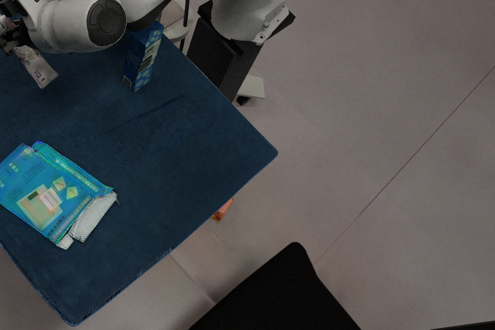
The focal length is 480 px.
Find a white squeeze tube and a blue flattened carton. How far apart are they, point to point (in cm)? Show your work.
White squeeze tube: at (33, 55), depth ≈ 98.9 cm
Blue flattened carton: at (49, 205), depth ≈ 98.0 cm
Difference across the image ≈ 30.9 cm
Depth difference = 98.9 − 98.0 = 0.9 cm
Distance = √(difference across the image² + depth difference²) = √(30.9² + 0.9²) = 30.9 cm
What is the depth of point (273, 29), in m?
1.26
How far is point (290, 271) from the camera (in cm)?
128.0
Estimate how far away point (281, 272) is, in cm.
127.4
